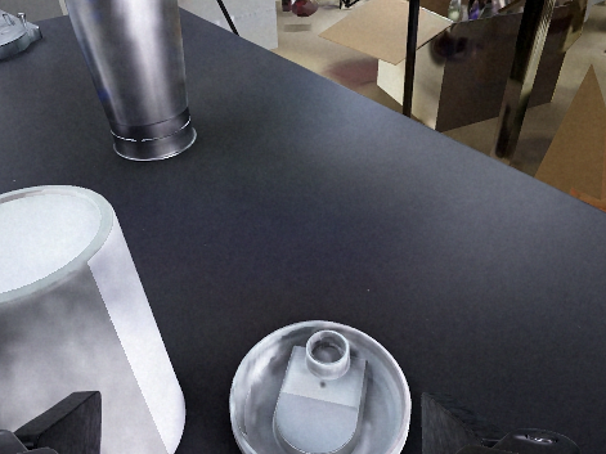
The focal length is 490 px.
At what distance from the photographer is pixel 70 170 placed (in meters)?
0.45

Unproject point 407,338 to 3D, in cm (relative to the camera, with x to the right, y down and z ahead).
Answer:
(5.9, 6.4, 28.6)

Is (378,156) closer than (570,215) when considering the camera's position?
No

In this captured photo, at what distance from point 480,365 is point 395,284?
2.81 inches

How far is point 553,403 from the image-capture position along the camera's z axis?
0.833ft

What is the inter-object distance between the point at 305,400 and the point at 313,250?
0.13 metres

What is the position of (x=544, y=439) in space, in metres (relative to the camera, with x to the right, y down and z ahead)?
(0.042, 0.037, 0.089)

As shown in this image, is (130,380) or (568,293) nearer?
(130,380)

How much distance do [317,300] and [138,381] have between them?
13.9 centimetres

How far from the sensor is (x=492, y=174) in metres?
0.42

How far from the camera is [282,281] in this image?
32.5 centimetres

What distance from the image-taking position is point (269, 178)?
1.400ft

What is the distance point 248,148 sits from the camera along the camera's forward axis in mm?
470

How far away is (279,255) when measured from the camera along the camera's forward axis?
34.6 centimetres

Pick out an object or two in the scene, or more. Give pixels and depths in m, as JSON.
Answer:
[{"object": "silver metal container", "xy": [153, 76], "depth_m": 0.410}]

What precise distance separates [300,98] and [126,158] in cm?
21.0

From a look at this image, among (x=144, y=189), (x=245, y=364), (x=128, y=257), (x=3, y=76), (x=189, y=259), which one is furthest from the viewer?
(x=3, y=76)

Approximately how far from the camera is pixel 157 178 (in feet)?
1.42
